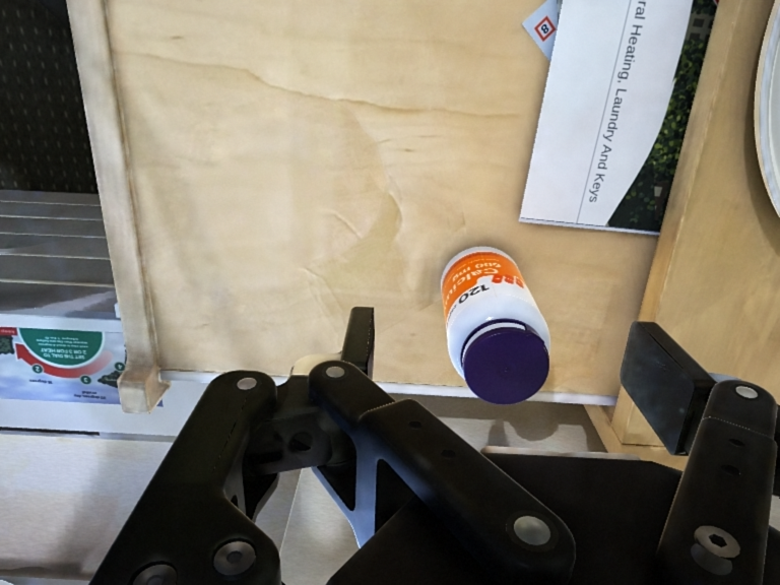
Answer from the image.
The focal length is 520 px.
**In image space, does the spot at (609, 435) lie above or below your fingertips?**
In the image, the spot at (609, 435) is below the fingertips.

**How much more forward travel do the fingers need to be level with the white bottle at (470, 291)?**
It's 9.2 cm.

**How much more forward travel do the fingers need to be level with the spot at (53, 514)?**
It's 15.3 cm.

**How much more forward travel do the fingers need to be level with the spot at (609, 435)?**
It's 13.9 cm.

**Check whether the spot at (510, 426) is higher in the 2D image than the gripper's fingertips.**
No.

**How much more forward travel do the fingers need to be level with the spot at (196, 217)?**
It's 15.7 cm.

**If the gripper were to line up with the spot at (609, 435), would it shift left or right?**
That's right.

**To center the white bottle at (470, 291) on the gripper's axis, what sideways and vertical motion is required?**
You'd move 0.4 cm right and 2.6 cm down.

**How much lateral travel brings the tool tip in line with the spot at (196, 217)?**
That's 15.9 cm left.

